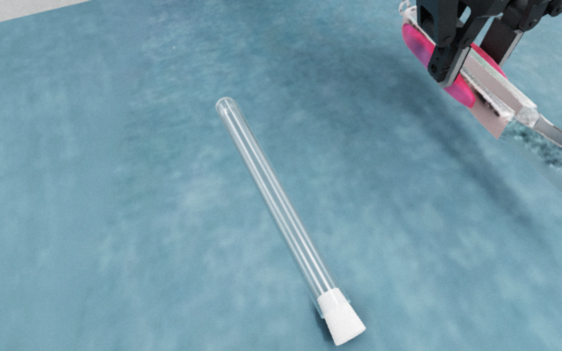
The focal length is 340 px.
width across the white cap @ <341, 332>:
2cm.
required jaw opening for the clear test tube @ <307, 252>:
2cm.
